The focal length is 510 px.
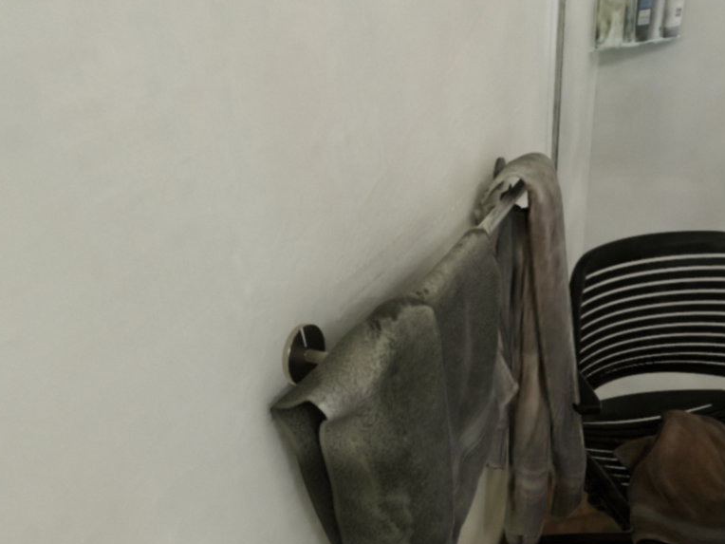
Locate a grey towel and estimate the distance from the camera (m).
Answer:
[385,420], 0.394 m

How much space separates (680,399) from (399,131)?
1092 mm

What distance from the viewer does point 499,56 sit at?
857 millimetres

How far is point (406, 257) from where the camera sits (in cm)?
62.2

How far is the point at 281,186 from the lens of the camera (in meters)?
0.41

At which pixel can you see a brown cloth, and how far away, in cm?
(691, 465), 98.7 cm

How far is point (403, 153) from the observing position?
590 mm

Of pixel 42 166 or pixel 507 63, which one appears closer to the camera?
pixel 42 166

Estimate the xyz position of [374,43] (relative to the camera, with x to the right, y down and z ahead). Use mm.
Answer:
(12, -216, 515)

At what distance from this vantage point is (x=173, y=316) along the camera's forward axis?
12.86 inches

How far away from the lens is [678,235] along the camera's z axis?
3.658 ft

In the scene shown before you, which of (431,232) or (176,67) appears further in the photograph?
(431,232)

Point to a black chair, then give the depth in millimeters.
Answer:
(600, 485), 992 millimeters

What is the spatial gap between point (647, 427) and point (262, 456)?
43.90 inches

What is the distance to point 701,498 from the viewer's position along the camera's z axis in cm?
94.4

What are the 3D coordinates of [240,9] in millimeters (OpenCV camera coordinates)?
(-81, -172, 362)

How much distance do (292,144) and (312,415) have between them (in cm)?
22.0

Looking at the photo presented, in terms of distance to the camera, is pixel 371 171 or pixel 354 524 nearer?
pixel 354 524

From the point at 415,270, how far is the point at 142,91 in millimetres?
408

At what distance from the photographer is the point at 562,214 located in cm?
82.0
